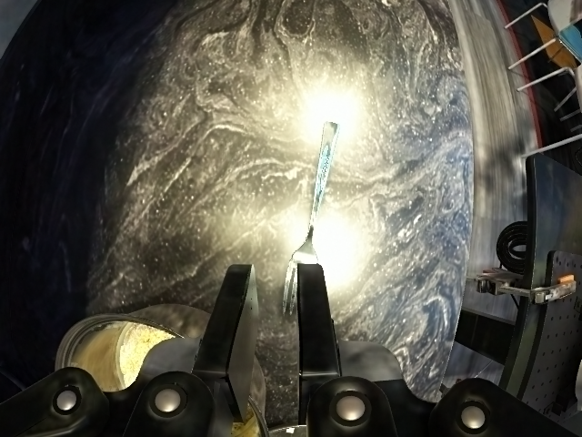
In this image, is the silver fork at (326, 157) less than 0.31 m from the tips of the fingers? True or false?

true

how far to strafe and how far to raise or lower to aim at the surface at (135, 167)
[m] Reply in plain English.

0.157 m left and 0.002 m up in the end effector's frame.

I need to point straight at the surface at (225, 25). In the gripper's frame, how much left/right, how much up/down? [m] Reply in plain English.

The sideways and vertical offset from the gripper's axis to the surface at (225, 25) is 0.076 m left and 0.162 m up.

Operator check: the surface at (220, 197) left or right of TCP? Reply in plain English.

Left, that's it.

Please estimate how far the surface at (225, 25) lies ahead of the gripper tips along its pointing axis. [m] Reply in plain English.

0.275 m more.

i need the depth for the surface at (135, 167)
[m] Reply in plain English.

Approximately 0.249 m.

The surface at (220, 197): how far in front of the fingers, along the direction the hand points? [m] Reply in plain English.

0.172 m ahead.

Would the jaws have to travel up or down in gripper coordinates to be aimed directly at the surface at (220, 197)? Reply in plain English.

In the end effector's frame, the vertical direction toward the surface at (220, 197) is down.

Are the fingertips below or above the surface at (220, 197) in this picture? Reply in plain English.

The fingertips appear below the surface at (220, 197) in the picture.

